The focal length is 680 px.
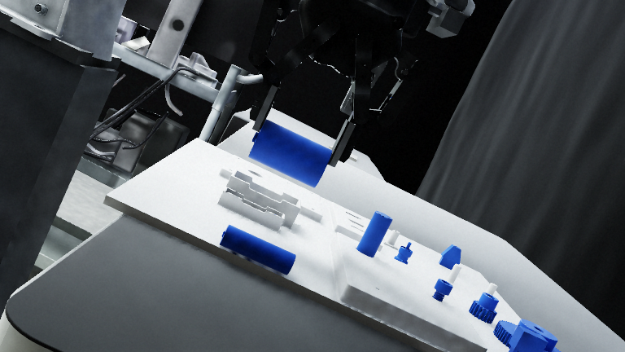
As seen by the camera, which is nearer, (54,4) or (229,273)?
(229,273)

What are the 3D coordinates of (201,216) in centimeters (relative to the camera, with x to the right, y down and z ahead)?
(-8.0, 2.9, 49.5)

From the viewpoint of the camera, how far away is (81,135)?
111.0 centimetres

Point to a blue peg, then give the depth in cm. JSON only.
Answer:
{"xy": [366, 244], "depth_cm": 56.2}

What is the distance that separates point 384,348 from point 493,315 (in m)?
0.207

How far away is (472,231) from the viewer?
1.325 meters

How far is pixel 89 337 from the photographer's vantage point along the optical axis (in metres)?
0.272

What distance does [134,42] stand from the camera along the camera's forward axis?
6.692 ft

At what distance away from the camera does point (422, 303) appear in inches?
19.52

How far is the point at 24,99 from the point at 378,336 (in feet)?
2.502

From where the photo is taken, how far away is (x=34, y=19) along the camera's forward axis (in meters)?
1.000

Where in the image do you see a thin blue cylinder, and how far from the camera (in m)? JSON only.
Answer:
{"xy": [250, 248], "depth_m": 0.445}

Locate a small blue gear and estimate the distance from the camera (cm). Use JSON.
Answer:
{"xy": [487, 305], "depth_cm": 59.8}

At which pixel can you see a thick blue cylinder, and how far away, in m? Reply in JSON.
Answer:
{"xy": [273, 151], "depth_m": 0.525}

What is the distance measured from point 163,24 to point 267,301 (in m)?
1.691

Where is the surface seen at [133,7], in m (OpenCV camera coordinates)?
(-0.523, -0.492, 2.003)

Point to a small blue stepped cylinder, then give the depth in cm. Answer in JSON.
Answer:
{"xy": [405, 254], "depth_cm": 66.8}

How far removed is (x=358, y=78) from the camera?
1.691ft

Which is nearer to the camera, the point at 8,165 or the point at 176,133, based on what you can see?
the point at 8,165

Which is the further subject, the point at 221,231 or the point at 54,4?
the point at 54,4

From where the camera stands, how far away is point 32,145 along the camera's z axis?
1015mm

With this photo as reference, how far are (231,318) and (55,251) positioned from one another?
202.5 cm
